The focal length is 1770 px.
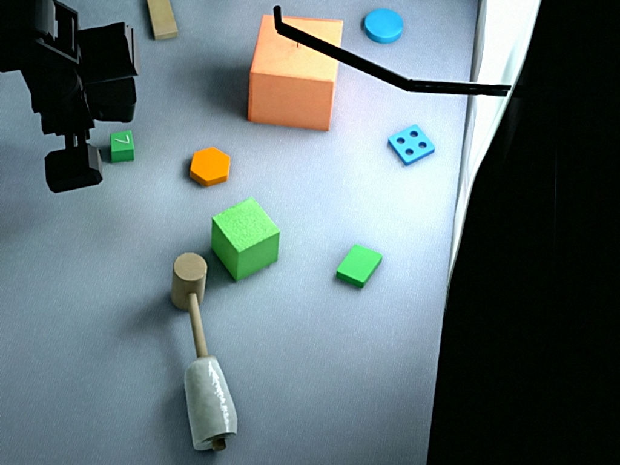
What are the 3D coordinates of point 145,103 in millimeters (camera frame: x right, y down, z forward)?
(-207, -163, 2229)

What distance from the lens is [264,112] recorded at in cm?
220.2

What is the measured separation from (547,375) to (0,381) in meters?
0.661

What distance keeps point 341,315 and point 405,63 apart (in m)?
0.400

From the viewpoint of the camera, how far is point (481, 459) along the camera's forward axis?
2.643 meters

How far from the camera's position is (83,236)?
6.909ft

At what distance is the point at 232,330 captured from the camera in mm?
2042

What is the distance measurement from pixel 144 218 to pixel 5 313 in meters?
0.208

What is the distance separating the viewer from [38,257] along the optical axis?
2.085m

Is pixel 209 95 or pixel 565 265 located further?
pixel 209 95

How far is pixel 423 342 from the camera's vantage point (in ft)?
6.715

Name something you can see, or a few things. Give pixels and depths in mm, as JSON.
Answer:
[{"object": "small tan rectangular block", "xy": [164, 31], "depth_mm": 2285}, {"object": "wooden mallet", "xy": [186, 282], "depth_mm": 2000}, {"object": "orange hexagonal block", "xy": [204, 166], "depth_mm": 2158}, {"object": "green textured block", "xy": [248, 247], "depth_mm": 2035}, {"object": "small green cube", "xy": [125, 148], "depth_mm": 2155}, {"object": "blue square block", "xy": [404, 148], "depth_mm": 2198}]

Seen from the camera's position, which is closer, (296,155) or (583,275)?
(296,155)

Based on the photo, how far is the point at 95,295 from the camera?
2.059 m

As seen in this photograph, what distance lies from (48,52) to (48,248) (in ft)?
0.964

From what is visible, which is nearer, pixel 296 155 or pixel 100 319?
pixel 100 319

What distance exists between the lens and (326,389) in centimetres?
200.4

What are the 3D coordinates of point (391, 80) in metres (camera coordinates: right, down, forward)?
(0.076, -0.143, 1.656)
